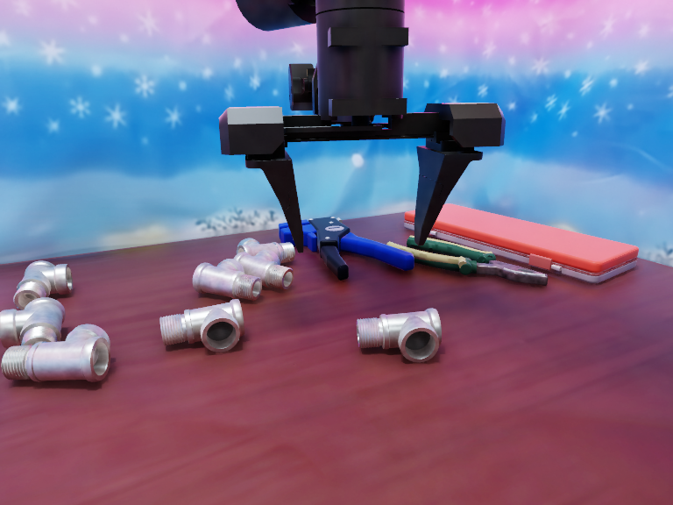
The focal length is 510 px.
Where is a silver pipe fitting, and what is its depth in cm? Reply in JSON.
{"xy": [421, 326], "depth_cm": 31.3}
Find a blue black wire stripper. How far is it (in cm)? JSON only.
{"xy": [336, 235], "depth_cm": 52.9}
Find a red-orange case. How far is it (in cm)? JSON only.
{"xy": [513, 235], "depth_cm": 52.9}
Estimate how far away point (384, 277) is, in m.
0.468
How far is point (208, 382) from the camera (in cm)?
29.8
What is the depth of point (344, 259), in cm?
52.0
